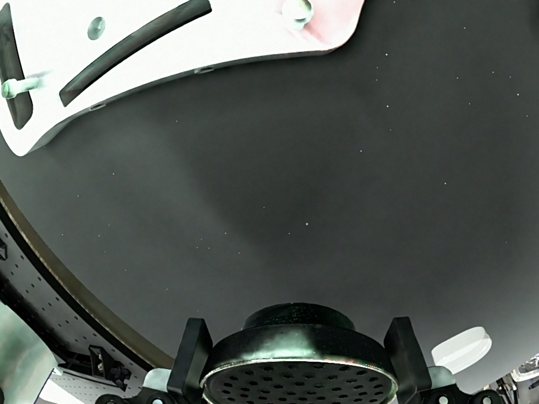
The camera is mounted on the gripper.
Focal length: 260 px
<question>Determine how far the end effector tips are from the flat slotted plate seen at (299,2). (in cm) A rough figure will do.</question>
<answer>13 cm</answer>
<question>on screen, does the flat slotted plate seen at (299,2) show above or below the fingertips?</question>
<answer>above</answer>
